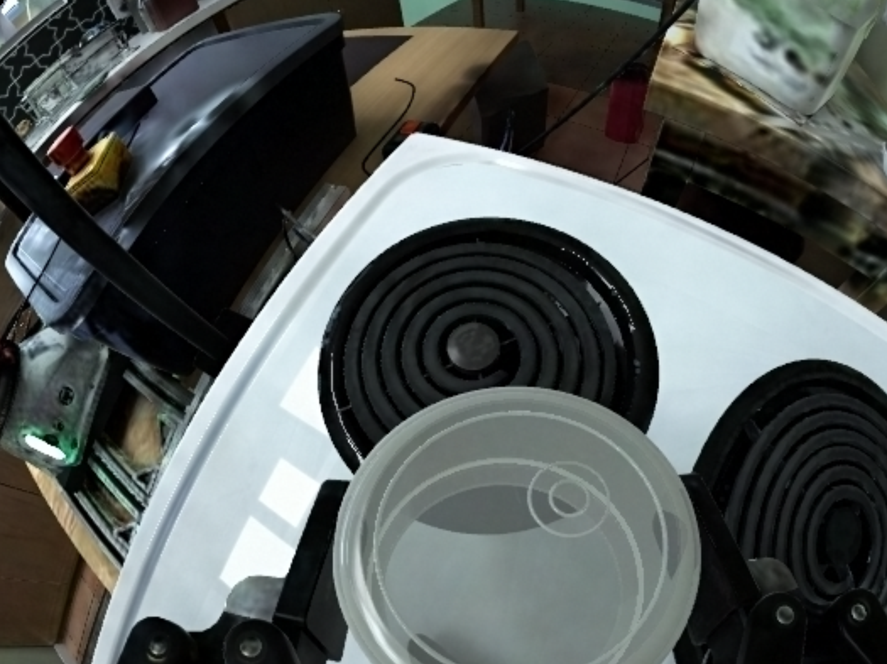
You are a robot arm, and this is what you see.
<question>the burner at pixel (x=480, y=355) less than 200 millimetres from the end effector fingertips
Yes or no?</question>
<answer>Yes.</answer>
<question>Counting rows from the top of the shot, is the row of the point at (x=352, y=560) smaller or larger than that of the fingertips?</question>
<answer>Larger.</answer>
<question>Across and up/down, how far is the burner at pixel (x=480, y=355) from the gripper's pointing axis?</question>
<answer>Left: 7 millimetres, down: 26 millimetres.</answer>
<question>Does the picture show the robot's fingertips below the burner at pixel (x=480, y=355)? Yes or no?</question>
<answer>Yes.</answer>
